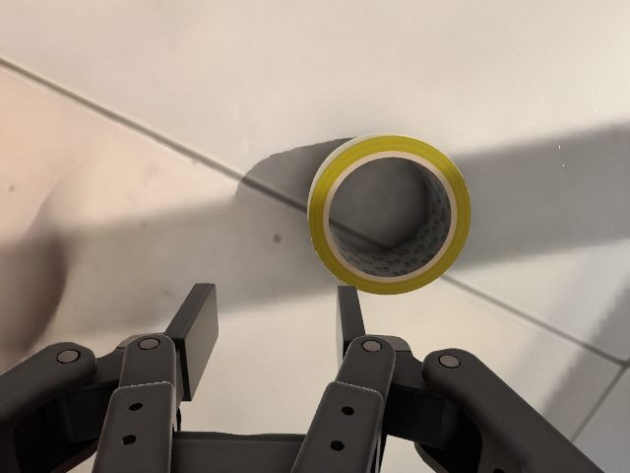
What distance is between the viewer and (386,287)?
0.913 ft

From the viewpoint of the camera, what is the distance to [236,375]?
356 millimetres

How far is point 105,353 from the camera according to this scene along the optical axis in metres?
0.351

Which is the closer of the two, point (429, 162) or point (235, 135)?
point (429, 162)

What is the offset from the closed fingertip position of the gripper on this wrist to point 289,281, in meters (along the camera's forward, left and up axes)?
(0.173, 0.005, -0.008)

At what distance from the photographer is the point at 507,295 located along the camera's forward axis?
0.339m

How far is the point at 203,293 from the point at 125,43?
0.736ft

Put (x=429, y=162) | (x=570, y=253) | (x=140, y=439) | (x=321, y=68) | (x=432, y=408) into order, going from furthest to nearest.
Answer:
(x=570, y=253)
(x=321, y=68)
(x=429, y=162)
(x=432, y=408)
(x=140, y=439)

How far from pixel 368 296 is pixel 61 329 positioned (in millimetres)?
235

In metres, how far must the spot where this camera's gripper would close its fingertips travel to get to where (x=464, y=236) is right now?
0.150

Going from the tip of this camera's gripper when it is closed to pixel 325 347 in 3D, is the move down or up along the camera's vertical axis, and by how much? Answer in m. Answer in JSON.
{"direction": "down", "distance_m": 0.060}

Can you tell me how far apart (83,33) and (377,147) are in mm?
207

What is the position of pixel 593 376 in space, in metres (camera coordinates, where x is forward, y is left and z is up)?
(0.355, -0.217, -0.109)

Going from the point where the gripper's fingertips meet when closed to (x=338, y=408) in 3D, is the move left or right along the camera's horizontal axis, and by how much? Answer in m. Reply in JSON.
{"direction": "right", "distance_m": 0.018}

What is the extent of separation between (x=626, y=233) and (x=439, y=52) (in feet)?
0.614

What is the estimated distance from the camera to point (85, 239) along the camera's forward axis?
1.082ft

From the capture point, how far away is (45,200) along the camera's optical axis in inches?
12.71

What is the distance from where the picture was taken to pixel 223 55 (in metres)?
0.300

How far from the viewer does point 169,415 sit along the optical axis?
0.283 feet

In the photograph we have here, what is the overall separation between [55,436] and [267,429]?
0.278 meters

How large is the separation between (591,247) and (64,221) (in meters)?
0.381

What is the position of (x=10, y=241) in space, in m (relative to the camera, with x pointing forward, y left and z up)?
(0.330, 0.221, -0.004)

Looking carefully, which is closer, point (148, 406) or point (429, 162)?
point (148, 406)

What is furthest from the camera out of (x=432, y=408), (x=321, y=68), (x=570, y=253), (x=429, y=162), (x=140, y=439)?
(x=570, y=253)

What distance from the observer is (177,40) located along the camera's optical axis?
0.976ft

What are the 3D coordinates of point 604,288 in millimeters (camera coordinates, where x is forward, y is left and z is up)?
(338, -215, -38)

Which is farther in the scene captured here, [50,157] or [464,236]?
[50,157]
